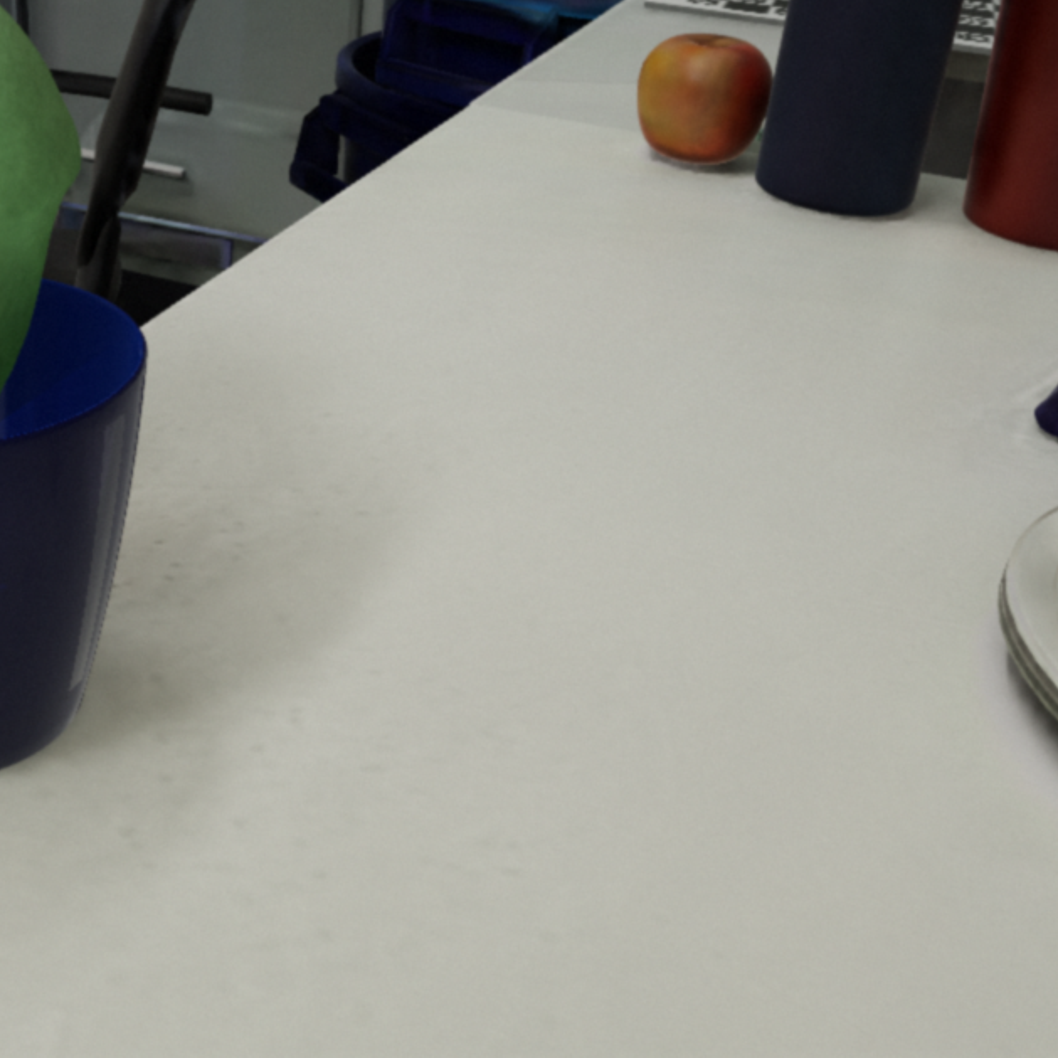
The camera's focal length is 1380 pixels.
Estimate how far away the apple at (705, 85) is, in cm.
69.0
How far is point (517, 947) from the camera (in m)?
0.238
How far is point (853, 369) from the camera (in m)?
0.470
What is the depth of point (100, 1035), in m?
0.216
